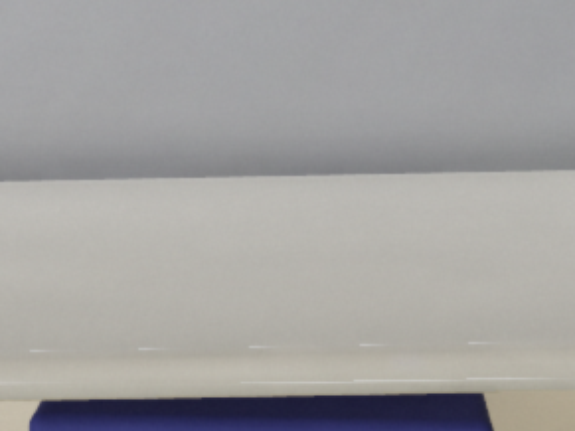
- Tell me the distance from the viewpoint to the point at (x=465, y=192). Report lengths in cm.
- 22.5 centimetres
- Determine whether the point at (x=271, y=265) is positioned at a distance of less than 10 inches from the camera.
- yes
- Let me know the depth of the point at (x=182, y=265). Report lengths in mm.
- 175 millimetres
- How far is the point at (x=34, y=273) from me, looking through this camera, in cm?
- 17.3 centimetres
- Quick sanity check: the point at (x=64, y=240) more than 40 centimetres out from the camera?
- no
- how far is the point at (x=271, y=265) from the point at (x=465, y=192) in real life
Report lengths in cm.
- 6.3 centimetres
